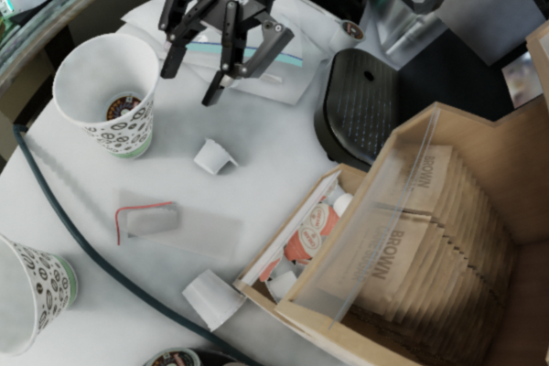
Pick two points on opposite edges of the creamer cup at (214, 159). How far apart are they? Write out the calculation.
Actual size ≈ 2.9 cm
Endpoints: (207, 170), (224, 148)
Size in the image = √((224 - 207)² + (170 - 148)²) = 28 px
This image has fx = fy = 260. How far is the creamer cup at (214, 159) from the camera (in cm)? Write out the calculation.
Depth = focal length × actual size / size in the image = 260 × 2.9 / 28 = 26.9 cm
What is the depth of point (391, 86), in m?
0.382
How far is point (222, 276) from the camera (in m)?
0.251
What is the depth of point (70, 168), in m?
0.230
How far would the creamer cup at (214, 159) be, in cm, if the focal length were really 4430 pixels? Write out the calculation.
Depth = focal length × actual size / size in the image = 4430 × 2.9 / 28 = 458.8 cm
